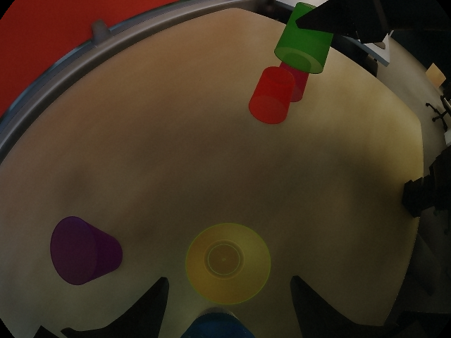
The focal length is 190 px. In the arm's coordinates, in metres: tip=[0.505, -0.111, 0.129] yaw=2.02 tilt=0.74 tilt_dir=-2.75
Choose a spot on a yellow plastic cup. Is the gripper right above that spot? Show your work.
Yellow plastic cup: pixel (237, 262)
Where the gripper would land: (222, 268)
Offset right in the image ≈ 0.019 m
Offset up in the image ≈ 0.007 m
Image right, in the arm's axes = (cos(yaw), sin(yaw)) = (cos(2.02), sin(2.02)) = (-0.434, 0.901)
Image up, in the arm's axes = (-sin(yaw), cos(yaw)) = (-0.901, -0.434)
Move = offset right × image right + offset up × image up = 0.019 × (-0.434, 0.901) + 0.007 × (-0.901, -0.434) = (-0.015, 0.014) m
Target = tip + move = (0.505, -0.111) + (-0.015, 0.014) = (0.490, -0.097) m
Distance to move = √((-0.015)² + 0.014²) = 0.021 m
Lined up (within 0.02 m)? 0.021 ≥ 0.02, so no
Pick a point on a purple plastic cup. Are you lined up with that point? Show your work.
Purple plastic cup: pixel (77, 251)
Where the gripper would land: (222, 268)
Offset right in the image ≈ -0.196 m
Offset up in the image ≈ -0.001 m
Image right, in the arm's axes = (cos(yaw), sin(yaw)) = (cos(2.02), sin(2.02)) = (-0.434, 0.901)
Image up, in the arm's axes = (-sin(yaw), cos(yaw)) = (-0.901, -0.434)
Move = offset right × image right + offset up × image up = -0.196 × (-0.434, 0.901) + (-0.001) × (-0.901, -0.434) = (0.086, -0.176) m
Target = tip + move = (0.505, -0.111) + (0.086, -0.176) = (0.591, -0.287) m
Distance to move = √(0.086² + (-0.176)²) = 0.196 m
Lined up (within 0.02 m)? 0.196 ≥ 0.02, so no
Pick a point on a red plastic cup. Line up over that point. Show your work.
Red plastic cup: pixel (275, 95)
Where the gripper would land: (222, 268)
Offset right in the image ≈ 0.077 m
Offset up in the image ≈ 0.242 m
Image right, in the arm's axes = (cos(yaw), sin(yaw)) = (cos(2.02), sin(2.02)) = (-0.434, 0.901)
Image up, in the arm's axes = (-sin(yaw), cos(yaw)) = (-0.901, -0.434)
Move = offset right × image right + offset up × image up = 0.077 × (-0.434, 0.901) + 0.242 × (-0.901, -0.434) = (-0.251, -0.036) m
Target = tip + move = (0.505, -0.111) + (-0.251, -0.036) = (0.254, -0.147) m
Distance to move = √((-0.251)² + (-0.036)²) = 0.254 m
Already lined up (within 0.02 m)? 0.254 ≥ 0.02, so no
